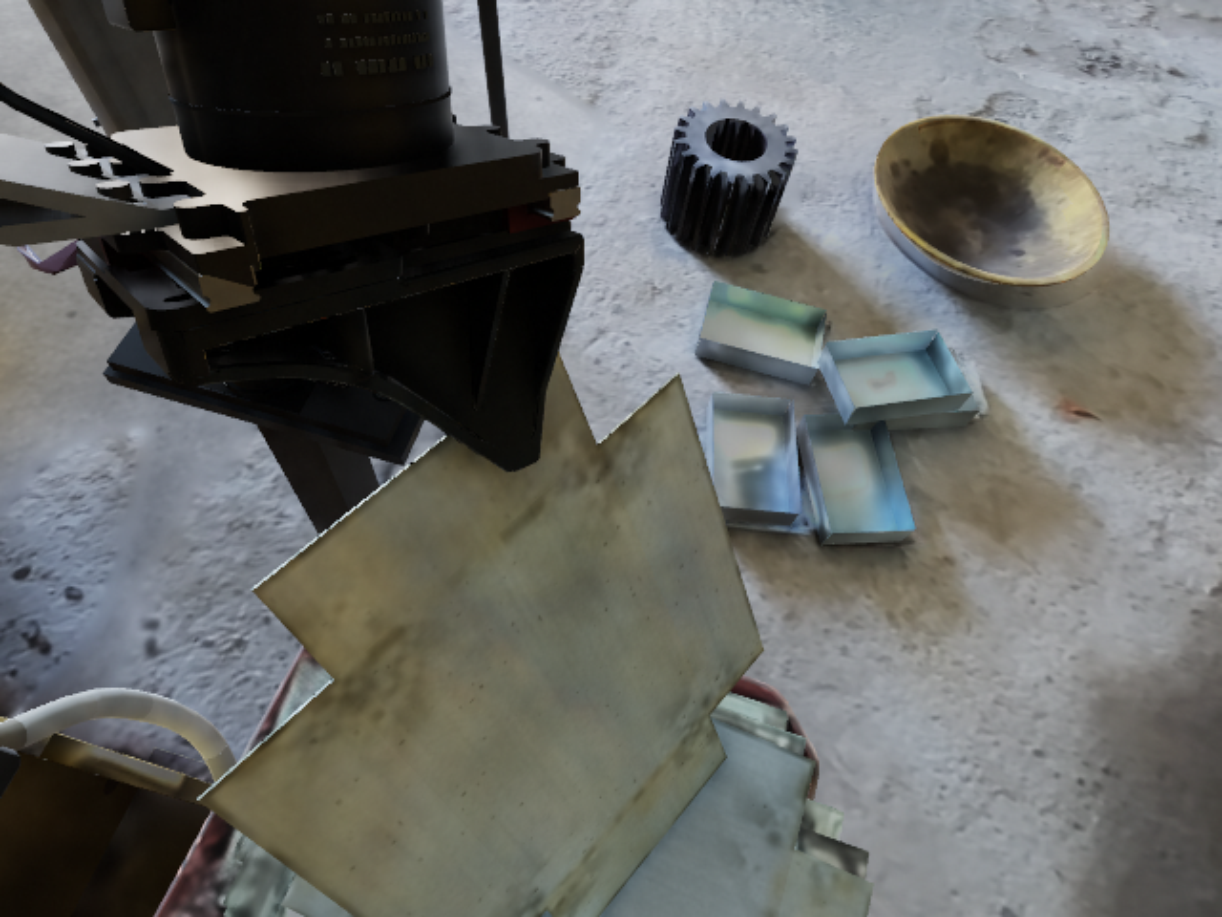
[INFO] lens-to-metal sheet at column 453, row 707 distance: 0.28 meters.
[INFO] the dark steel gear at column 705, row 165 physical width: 0.20 meters.
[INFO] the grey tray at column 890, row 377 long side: 0.20 meters.
